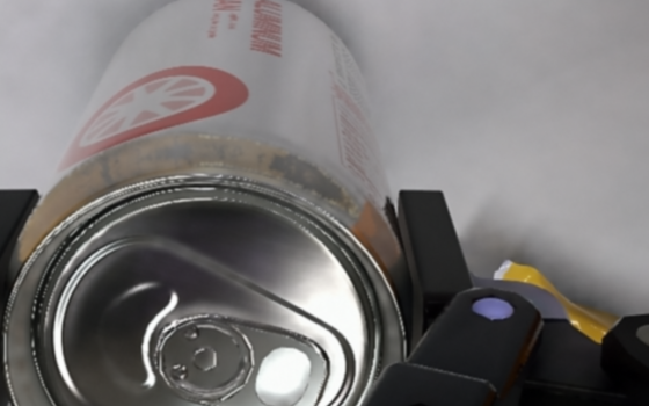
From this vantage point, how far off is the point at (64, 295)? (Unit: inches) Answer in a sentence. The distance from the camera to the point at (64, 295) is 5.7 inches.
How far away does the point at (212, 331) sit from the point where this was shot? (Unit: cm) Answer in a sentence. The point at (212, 331) is at a depth of 14.5 centimeters.
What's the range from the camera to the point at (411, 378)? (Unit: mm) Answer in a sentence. The point at (411, 378) lies at roughly 112 millimeters from the camera.
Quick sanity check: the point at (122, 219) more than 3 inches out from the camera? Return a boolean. True
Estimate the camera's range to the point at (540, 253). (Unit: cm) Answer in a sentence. From where the picture was taken, the point at (540, 253) is about 26.3 centimeters away.
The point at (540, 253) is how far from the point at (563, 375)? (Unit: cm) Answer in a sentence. Measured in 3D, the distance from the point at (563, 375) to the point at (540, 253) is 13.5 centimeters.
